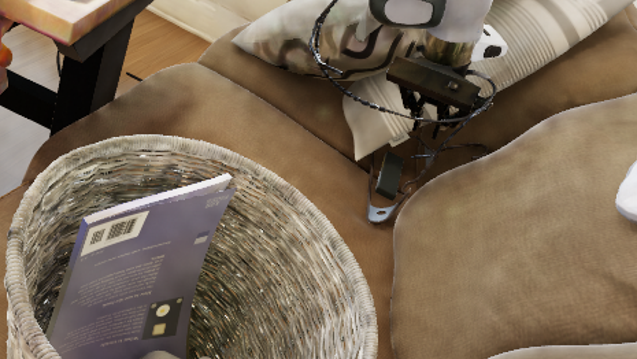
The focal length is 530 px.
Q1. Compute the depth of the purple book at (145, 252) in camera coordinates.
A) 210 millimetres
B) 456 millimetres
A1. B)

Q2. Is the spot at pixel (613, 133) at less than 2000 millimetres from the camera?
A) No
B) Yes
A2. B)

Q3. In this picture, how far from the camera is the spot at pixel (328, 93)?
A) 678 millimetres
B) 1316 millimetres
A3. B)

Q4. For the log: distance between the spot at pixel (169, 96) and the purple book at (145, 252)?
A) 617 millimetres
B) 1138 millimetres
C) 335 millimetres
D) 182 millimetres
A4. A)

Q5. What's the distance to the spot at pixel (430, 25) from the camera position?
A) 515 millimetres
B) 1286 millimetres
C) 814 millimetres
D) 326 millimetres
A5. C)

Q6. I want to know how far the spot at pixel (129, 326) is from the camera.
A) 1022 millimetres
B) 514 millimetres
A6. B)

